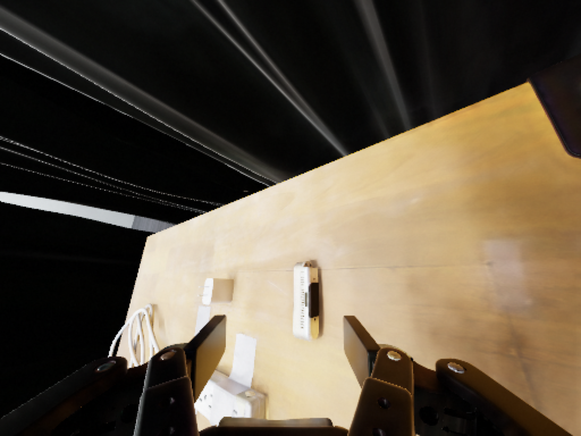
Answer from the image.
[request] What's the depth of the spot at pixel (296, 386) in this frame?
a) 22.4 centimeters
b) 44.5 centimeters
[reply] a) 22.4 centimeters
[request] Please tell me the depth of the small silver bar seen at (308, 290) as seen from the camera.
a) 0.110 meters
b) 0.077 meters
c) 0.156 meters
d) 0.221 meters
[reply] d) 0.221 meters
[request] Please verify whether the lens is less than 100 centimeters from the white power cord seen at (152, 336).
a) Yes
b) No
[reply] a) Yes
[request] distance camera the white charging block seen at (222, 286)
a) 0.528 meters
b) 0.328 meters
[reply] b) 0.328 meters
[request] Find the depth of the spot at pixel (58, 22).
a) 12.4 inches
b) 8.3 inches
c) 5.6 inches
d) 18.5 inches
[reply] c) 5.6 inches
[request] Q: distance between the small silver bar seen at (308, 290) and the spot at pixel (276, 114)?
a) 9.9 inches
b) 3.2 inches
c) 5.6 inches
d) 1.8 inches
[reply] a) 9.9 inches
